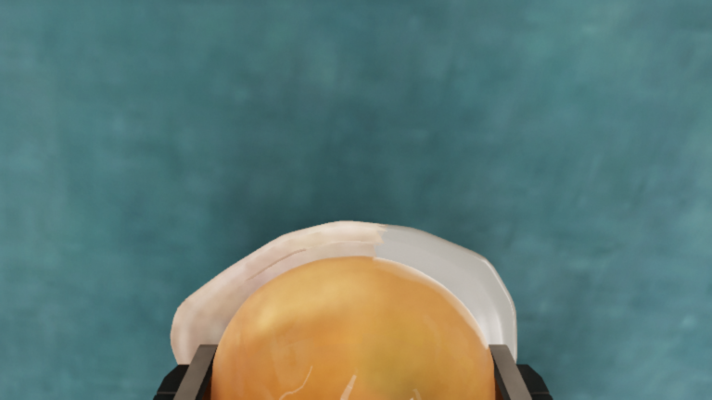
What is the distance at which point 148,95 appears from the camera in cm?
15.9

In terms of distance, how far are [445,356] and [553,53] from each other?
10.0 centimetres

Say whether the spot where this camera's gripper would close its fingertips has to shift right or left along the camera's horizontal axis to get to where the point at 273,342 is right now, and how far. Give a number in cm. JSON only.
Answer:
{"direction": "left", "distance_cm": 1.7}

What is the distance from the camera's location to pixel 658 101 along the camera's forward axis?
159mm

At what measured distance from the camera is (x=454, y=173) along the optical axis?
0.552 ft

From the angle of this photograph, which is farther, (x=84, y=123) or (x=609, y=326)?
(x=609, y=326)

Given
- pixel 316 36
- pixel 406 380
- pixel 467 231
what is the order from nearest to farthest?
pixel 406 380 < pixel 316 36 < pixel 467 231

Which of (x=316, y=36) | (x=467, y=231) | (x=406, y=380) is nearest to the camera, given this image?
(x=406, y=380)

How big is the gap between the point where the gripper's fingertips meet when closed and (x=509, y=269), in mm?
73

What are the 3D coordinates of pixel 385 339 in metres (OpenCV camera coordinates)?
(0.006, 0.030, 0.107)

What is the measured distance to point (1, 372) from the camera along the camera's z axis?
0.20m

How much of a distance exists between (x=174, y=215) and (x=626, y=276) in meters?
0.16

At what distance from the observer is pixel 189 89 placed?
15.9 centimetres

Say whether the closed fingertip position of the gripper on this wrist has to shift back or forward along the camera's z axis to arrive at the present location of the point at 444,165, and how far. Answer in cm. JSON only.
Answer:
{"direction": "forward", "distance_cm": 2.6}

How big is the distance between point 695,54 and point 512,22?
0.192 ft

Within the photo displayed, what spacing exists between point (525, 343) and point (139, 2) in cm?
17.9

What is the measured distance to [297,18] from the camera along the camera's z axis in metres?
0.15

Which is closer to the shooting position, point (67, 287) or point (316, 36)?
point (316, 36)

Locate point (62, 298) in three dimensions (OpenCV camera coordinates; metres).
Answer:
(-0.110, 0.037, 0.186)

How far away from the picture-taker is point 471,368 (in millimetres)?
114

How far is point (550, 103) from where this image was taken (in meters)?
0.16

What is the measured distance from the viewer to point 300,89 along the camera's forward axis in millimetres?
158

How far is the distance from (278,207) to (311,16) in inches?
2.51

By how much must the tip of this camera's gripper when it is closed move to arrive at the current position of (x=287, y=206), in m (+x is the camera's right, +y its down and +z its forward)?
(-0.023, -0.046, 0.031)

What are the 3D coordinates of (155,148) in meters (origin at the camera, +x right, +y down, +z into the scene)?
(-0.067, -0.017, 0.166)

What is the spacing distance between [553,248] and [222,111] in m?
0.12

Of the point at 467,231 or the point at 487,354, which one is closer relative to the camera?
the point at 487,354
